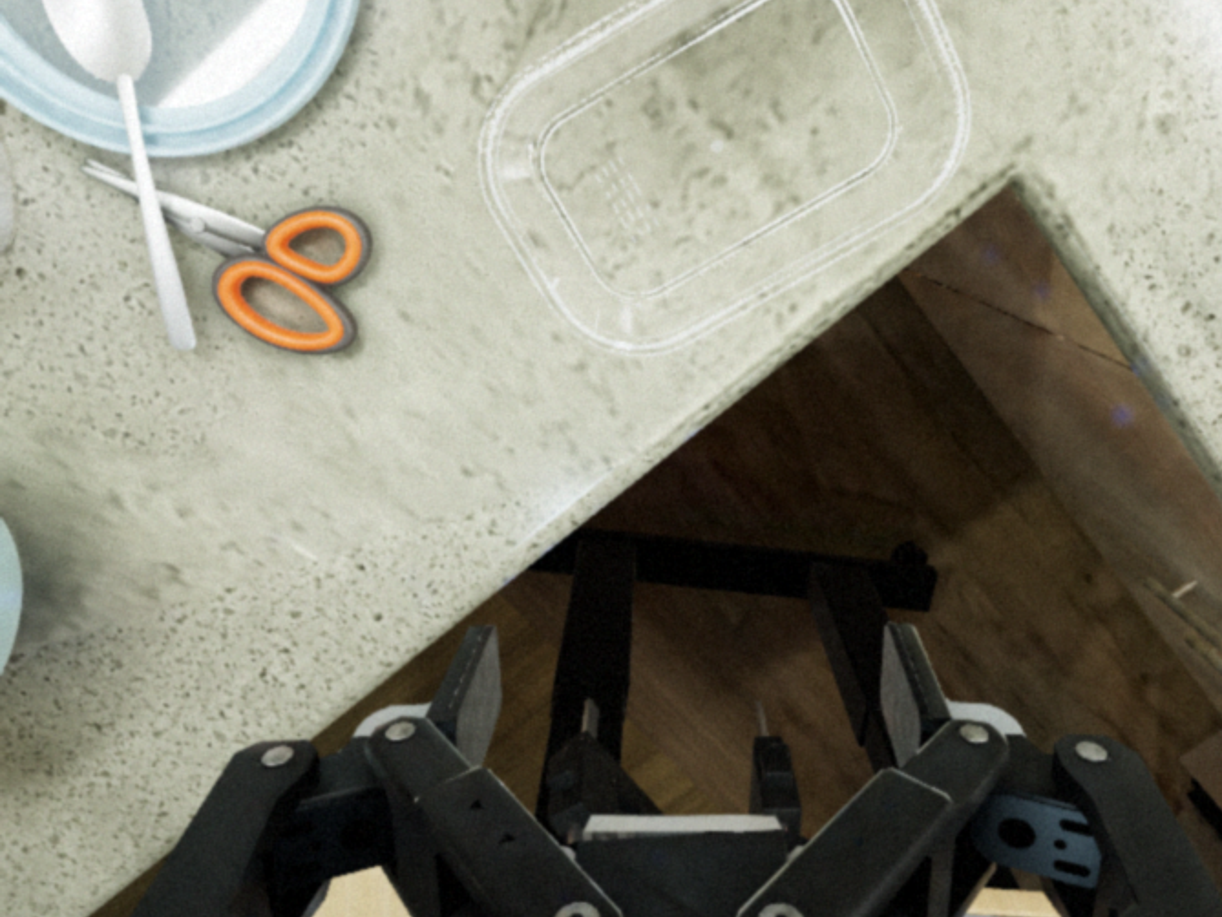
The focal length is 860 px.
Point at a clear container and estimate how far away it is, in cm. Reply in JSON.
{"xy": [835, 86], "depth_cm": 39.6}
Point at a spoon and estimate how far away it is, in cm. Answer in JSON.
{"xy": [84, 13], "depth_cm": 36.6}
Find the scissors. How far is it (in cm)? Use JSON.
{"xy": [316, 285], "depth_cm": 40.3}
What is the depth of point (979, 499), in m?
1.399
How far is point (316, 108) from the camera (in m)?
0.389
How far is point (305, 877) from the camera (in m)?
0.142
